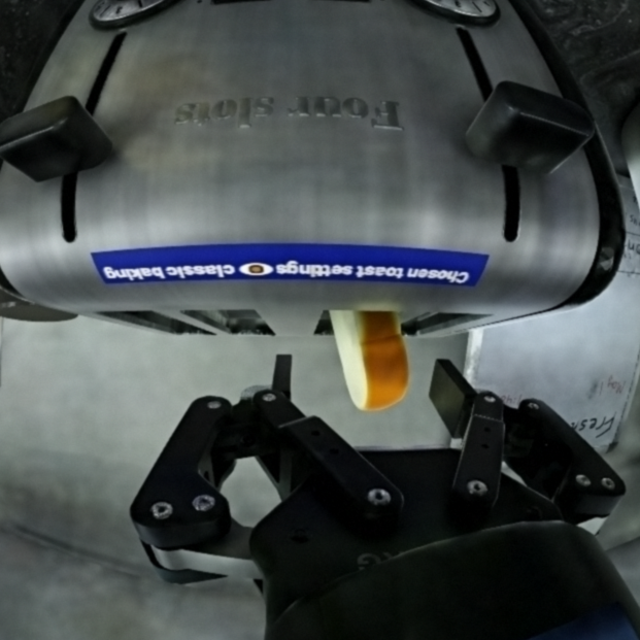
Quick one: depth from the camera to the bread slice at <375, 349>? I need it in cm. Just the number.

16.3

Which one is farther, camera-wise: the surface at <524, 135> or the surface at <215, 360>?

surface at <215, 360>

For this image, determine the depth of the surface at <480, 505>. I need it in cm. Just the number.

6.9

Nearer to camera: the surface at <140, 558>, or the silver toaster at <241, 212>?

silver toaster at <241, 212>

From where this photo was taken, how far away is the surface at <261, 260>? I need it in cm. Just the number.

10.4

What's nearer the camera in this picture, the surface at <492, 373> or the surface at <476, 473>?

surface at <476, 473>

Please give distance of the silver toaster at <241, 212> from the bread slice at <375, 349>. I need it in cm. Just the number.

9.4

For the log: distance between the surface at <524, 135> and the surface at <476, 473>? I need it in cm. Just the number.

9.0

